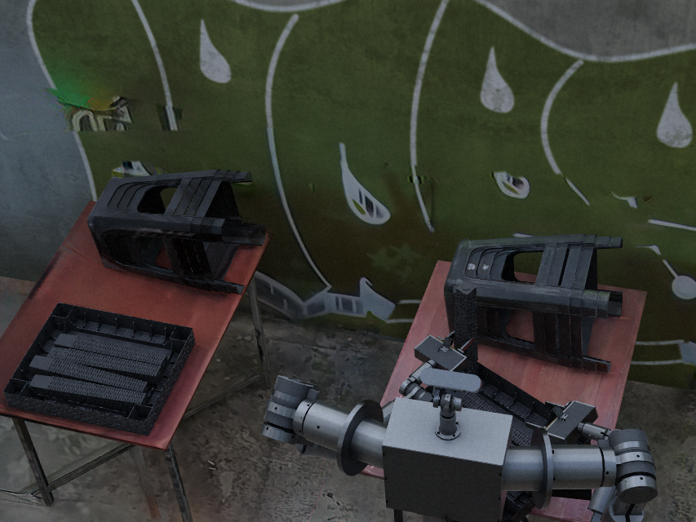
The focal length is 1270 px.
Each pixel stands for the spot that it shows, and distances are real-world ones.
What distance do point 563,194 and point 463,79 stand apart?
0.615m

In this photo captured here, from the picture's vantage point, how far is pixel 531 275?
485.6 centimetres

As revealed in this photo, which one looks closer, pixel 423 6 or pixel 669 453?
pixel 423 6

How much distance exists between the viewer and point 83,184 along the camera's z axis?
17.854ft

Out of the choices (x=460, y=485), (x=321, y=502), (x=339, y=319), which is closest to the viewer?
(x=460, y=485)

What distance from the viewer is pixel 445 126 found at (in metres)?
4.658

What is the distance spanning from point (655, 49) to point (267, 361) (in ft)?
6.985

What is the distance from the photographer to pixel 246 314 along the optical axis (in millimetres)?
5796

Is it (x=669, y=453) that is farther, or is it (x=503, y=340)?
(x=669, y=453)

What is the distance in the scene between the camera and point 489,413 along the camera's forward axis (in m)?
3.427

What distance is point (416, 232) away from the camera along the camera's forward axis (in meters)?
5.109

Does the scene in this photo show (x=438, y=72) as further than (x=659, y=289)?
No

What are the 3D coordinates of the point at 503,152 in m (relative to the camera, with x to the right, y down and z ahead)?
(0.570, -0.401, 4.676)

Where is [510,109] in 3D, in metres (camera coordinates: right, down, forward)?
(0.578, -0.539, 4.525)

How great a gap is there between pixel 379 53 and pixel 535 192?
31.84 inches

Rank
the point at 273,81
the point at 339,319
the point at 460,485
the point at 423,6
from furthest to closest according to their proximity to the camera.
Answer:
the point at 339,319
the point at 273,81
the point at 423,6
the point at 460,485

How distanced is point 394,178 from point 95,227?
1160 millimetres

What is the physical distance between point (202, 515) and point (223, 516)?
0.082 m

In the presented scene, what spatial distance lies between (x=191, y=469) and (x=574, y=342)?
5.683ft

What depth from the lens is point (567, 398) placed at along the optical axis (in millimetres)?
4423

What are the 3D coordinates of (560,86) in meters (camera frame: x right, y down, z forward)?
(0.736, -0.602, 4.398)

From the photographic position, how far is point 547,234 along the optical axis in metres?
4.922

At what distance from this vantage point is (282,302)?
566.2cm
